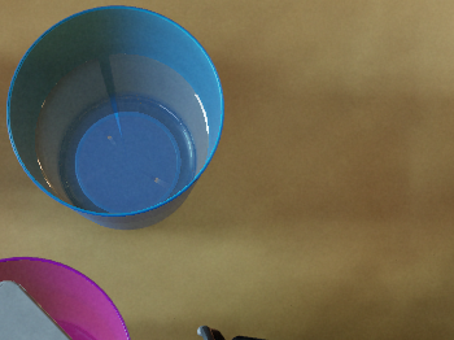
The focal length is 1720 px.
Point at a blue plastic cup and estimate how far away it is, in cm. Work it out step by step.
Pixel: (132, 90)
Edge pixels: (59, 203), (170, 19)
Size in pixels = √((170 - 59)² + (203 - 19)²) = 215 px
Actual size ≈ 8.2 cm
Depth = focal length × actual size / size in pixels = 1720 × 8.2 / 215 = 65.6 cm
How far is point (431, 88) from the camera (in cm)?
69.4
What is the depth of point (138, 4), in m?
0.710
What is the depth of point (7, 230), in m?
0.688
